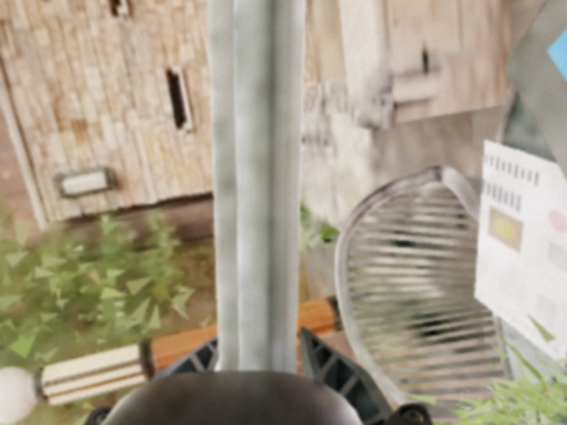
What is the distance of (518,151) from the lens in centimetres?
53.3

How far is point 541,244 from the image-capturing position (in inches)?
20.57

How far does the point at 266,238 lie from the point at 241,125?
0.03 m

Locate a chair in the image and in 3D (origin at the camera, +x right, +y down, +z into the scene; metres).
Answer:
[420,180], at (0.204, -0.047, 0.776)

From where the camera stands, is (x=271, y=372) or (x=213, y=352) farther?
(x=213, y=352)

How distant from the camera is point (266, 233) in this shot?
122 mm

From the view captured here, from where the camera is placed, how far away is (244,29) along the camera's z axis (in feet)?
0.36

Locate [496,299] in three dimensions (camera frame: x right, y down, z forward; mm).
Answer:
(256, 105, 613)

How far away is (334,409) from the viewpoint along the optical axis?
4.6 centimetres

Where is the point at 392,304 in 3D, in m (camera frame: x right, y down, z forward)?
(0.214, 0.182, 1.005)

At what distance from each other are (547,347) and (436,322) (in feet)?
1.54

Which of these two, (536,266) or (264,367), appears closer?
(264,367)

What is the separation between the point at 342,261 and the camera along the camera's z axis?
976 mm

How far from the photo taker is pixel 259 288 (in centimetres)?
12.5

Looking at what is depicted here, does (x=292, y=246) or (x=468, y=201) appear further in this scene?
(x=468, y=201)

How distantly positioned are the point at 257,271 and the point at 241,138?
3.2cm

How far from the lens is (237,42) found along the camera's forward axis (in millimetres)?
111

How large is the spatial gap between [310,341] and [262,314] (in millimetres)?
41
